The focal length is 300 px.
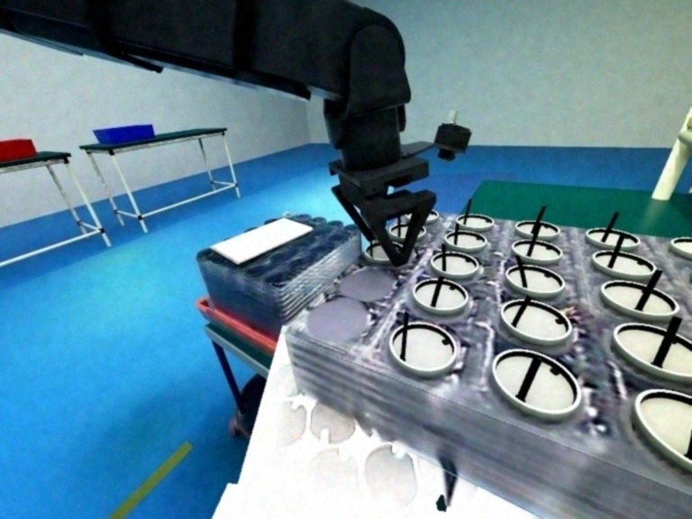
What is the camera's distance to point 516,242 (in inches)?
13.40

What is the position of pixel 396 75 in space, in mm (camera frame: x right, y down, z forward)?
(39, -140, 226)

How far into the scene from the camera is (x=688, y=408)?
166 millimetres

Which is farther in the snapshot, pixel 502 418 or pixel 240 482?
pixel 240 482

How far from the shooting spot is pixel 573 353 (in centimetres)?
21.1

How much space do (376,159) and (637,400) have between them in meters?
0.24

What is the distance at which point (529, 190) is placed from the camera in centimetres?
74.6

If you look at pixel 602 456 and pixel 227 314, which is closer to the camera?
pixel 602 456

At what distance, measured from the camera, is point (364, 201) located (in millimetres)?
251

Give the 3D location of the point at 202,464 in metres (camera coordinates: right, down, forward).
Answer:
(-0.481, 0.687, 0.993)

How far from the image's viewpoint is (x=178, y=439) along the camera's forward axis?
1.07 m

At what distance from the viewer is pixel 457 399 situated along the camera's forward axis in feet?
0.60

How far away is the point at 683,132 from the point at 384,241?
0.72 m

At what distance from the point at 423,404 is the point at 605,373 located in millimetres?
118

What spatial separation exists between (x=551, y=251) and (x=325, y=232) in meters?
0.56

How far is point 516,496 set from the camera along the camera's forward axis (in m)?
0.19

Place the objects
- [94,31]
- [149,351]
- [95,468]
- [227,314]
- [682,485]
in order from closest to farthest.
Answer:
[682,485] → [94,31] → [227,314] → [95,468] → [149,351]
